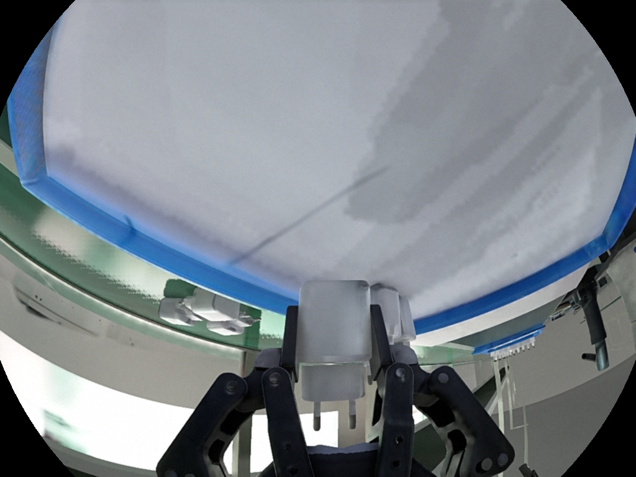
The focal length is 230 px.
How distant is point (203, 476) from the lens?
43 millimetres

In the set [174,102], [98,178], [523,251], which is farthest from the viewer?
[523,251]

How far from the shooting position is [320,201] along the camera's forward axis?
114 millimetres

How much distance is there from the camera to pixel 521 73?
5.0cm

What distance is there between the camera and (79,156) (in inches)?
3.03

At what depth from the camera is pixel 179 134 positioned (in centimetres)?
8.0

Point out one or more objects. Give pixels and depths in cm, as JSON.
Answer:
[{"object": "white charger", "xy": [331, 339], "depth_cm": 10.6}, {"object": "blue tray", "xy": [479, 349], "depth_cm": 75.9}]

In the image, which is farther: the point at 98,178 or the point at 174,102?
the point at 98,178

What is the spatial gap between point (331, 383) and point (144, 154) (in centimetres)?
14.5

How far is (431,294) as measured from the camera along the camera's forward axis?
8.47 inches

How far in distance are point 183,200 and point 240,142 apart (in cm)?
5.3

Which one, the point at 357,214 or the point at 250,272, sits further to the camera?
the point at 250,272

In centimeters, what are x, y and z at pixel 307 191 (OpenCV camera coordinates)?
(-0.5, -2.2, 10.9)

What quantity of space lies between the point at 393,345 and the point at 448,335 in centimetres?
44.1

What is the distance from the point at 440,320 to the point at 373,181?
0.24m

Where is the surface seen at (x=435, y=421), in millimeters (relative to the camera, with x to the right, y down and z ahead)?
(55, 86, 76)

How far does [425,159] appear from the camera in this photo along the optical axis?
9.1 centimetres

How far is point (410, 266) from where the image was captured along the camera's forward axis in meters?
0.17
